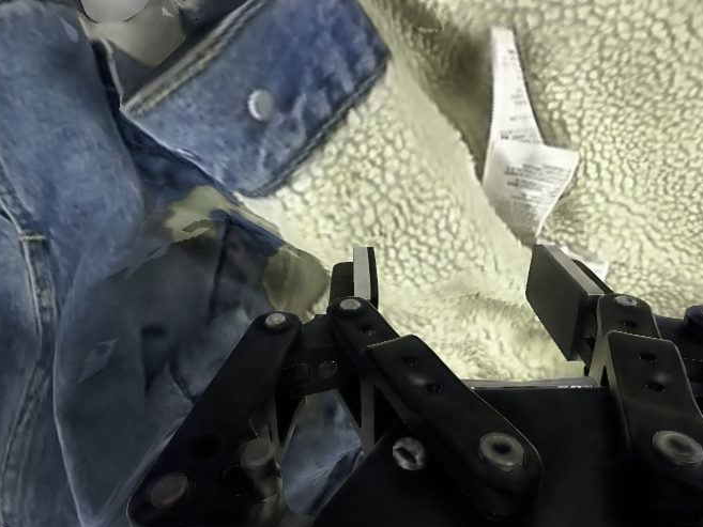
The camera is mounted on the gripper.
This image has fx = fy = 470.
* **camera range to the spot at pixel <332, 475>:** 0.31 m
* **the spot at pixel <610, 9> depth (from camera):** 0.17 m
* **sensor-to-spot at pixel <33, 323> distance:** 0.24 m
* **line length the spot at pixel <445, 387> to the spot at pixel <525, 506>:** 0.02 m
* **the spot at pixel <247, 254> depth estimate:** 0.28 m
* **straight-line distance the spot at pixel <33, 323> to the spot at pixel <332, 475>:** 0.20 m
